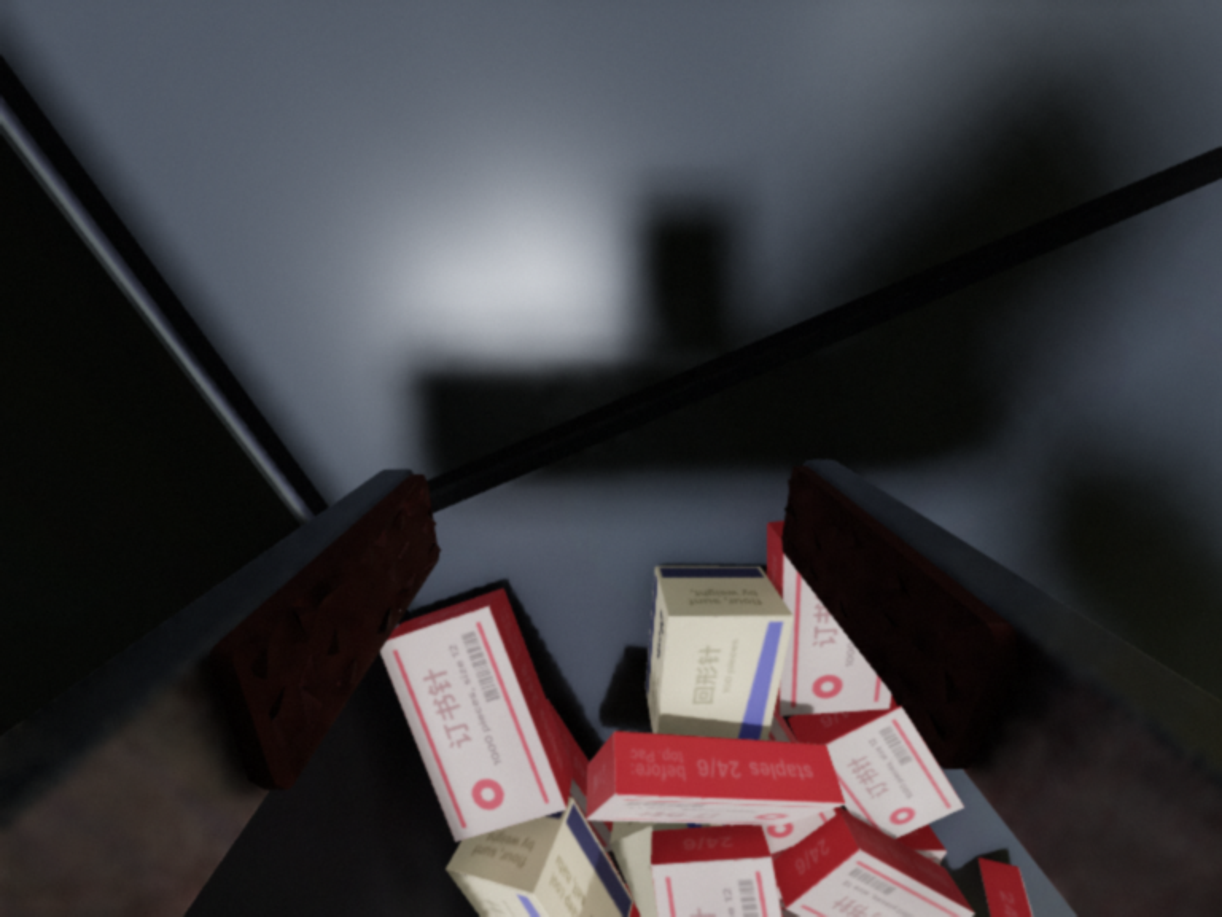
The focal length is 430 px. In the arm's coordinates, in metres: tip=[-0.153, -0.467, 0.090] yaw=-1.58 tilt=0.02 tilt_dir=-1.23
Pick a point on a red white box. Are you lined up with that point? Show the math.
Red white box: pixel (670, 785)
Spot straight below the gripper: (603, 427)
Error right in the picture ≈ 0.016 m
Error up in the picture ≈ -0.088 m
Picture right, in the arm's axes = (cos(yaw), sin(yaw)) = (cos(-1.58), sin(-1.58)) = (-0.009, -1.000)
Picture up, in the arm's axes = (-sin(yaw), cos(yaw)) = (1.000, -0.009)
Move = error right × picture right + error up × picture up = 0.016 × (-0.009, -1.000) + (-0.088) × (1.000, -0.009) = (-0.088, -0.015) m
New position = tip + move = (-0.153, -0.467) + (-0.088, -0.015) = (-0.241, -0.482) m
Distance to move = √((-0.088)² + (-0.015)²) = 0.089 m
Lined up (within 0.02 m)? 0.089 ≥ 0.02, so no
